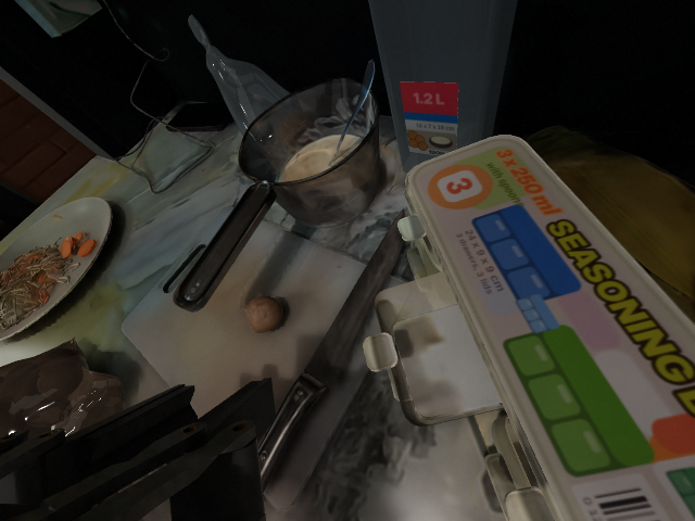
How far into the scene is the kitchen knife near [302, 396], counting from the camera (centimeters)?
22.0 cm.

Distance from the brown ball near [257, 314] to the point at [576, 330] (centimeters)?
22.3 cm.

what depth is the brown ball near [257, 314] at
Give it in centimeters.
25.2 cm.

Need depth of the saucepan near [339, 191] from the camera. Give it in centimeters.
26.6 cm.

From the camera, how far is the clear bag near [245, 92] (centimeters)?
37.3 cm.

